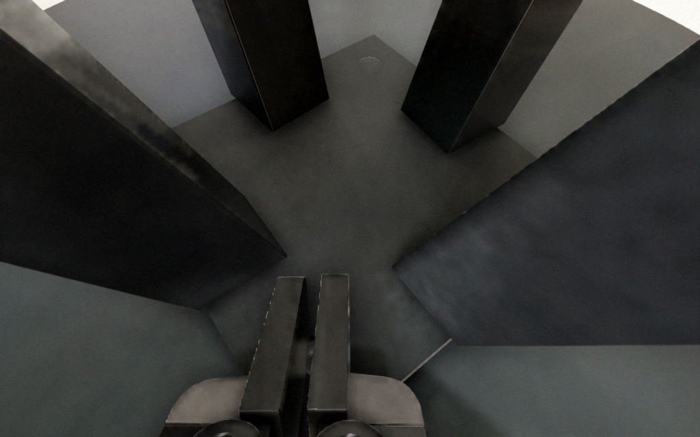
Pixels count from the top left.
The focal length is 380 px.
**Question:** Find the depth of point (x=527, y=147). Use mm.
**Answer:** about 162 millimetres

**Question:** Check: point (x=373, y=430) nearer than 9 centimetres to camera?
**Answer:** yes

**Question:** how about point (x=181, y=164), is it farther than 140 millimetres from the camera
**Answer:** no

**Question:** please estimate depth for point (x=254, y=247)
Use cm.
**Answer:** about 10.3 centimetres

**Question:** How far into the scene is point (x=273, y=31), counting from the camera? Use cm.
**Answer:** about 12.7 centimetres

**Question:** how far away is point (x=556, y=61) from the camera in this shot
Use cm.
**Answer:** about 19.3 centimetres

